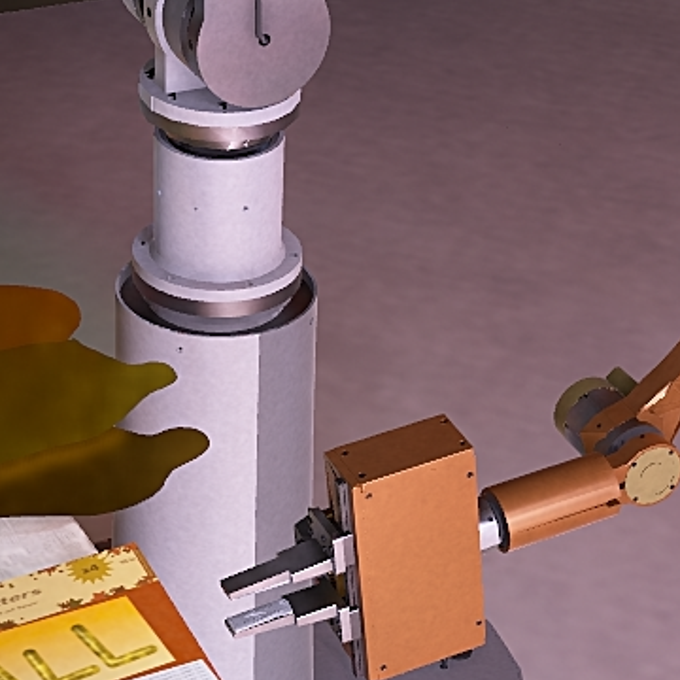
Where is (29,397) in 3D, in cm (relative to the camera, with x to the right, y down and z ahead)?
(-21.9, 4.1, 194.2)

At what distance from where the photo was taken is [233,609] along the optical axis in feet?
7.420

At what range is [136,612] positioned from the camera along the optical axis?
1.692 metres

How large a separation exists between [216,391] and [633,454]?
0.500 metres

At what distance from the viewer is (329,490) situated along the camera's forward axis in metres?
1.689

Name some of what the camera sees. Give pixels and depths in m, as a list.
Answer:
- card [80,679]: 1.637 m

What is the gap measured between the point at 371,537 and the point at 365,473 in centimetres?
4.3

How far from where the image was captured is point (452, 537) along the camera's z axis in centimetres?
169.6

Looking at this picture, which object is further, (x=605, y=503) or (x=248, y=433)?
(x=248, y=433)

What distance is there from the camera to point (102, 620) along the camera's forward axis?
1686mm

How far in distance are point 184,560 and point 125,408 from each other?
333mm

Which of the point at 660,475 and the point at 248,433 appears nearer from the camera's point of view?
the point at 660,475

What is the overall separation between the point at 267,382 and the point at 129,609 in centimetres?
49.5

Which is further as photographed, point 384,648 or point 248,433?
point 248,433

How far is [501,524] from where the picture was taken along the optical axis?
172.0cm

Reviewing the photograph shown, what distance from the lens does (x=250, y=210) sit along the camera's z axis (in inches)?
83.39

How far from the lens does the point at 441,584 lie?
1.711 metres

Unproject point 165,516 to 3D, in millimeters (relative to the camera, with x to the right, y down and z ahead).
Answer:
(-142, 144, 2225)
